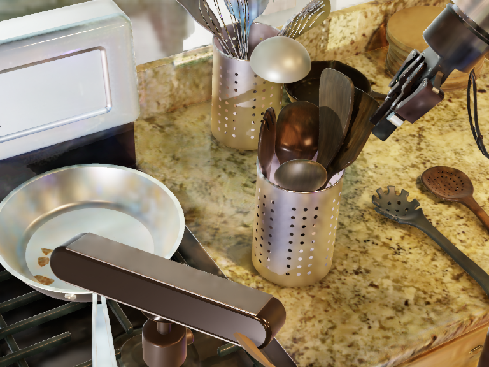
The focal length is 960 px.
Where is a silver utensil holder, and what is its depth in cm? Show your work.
Location: (321, 238)
Edge pixels: (254, 215), (336, 227)
Size in the image = sqrt((336 - 254)**2 + (227 - 215)**2) = 83 px
Physical size ~ 11.6 cm
Depth = focal length * physical size / size in the image = 960 * 11.6 / 83 = 134.2 cm
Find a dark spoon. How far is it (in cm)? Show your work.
Location: (304, 169)
Edge pixels: (273, 175), (327, 175)
Size in the image = 327 - 273 = 54 px
Physical size ~ 6.9 cm
Depth = focal length * physical size / size in the image = 960 * 6.9 / 54 = 122.7 cm
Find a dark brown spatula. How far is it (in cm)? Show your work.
Location: (332, 86)
Edge pixels: (334, 157), (337, 70)
Size in the image = sqrt((337 - 334)**2 + (157 - 70)**2) = 87 px
Physical size ~ 11.7 cm
Depth = focal length * physical size / size in the image = 960 * 11.7 / 87 = 129.1 cm
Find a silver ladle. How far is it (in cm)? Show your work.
Location: (270, 57)
Edge pixels: (249, 59), (310, 59)
Size in the image = 310 - 249 = 61 px
Physical size ~ 9.0 cm
Depth = focal length * physical size / size in the image = 960 * 9.0 / 61 = 141.6 cm
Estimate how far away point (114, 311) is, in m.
1.291
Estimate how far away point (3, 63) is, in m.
1.303
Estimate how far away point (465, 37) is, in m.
1.117
